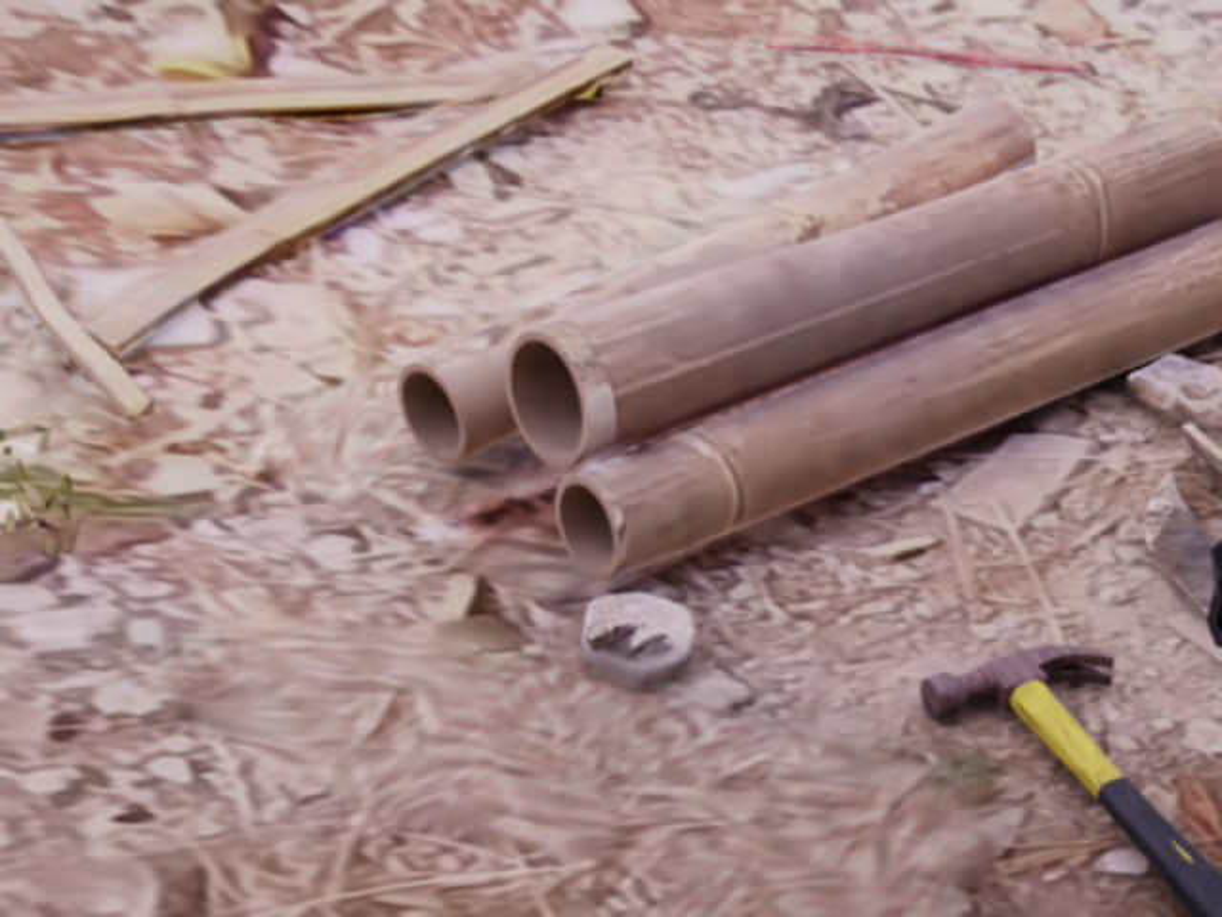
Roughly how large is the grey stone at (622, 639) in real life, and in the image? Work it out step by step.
Real span ≈ 6.6 cm
Opposite edges: (582, 639), (696, 639)
Apparent span = 696 − 582 = 114 px
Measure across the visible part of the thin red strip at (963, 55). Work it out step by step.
Real span ≈ 24.4 cm
Opposite edges: (765, 40), (1089, 66)
Apparent span = √((1089 − 765)² + (66 − 40)²) = 325 px
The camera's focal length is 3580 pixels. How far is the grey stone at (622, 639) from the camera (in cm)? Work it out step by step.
Depth = focal length × real span / apparent span = 3580 × 6.6 / 114 = 207.3 cm
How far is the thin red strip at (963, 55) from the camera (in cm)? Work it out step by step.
Depth = focal length × real span / apparent span = 3580 × 24.4 / 325 = 268.8 cm
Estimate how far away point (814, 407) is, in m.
2.147
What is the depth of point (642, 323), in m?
2.094
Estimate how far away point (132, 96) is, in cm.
262.3
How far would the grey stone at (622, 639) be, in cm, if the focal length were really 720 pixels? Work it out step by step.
Depth = focal length × real span / apparent span = 720 × 6.6 / 114 = 41.7 cm
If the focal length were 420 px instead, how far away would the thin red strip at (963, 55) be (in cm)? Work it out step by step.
Depth = focal length × real span / apparent span = 420 × 24.4 / 325 = 31.5 cm
